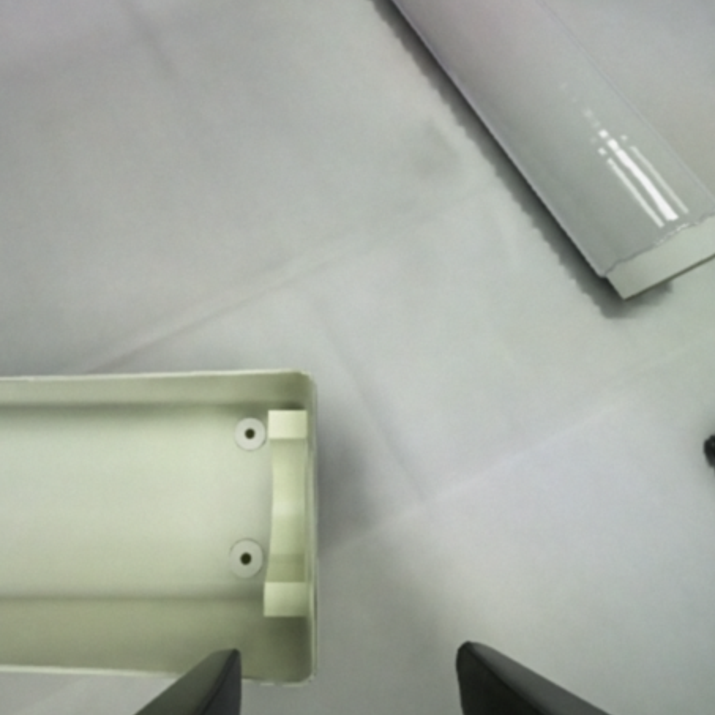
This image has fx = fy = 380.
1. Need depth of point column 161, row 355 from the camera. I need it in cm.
17.9
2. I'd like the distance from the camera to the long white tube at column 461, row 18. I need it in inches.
8.0
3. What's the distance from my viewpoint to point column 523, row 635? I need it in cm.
17.1
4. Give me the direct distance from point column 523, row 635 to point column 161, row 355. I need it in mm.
205
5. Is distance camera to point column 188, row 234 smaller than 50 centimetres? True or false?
true
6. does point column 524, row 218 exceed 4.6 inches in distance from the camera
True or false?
true
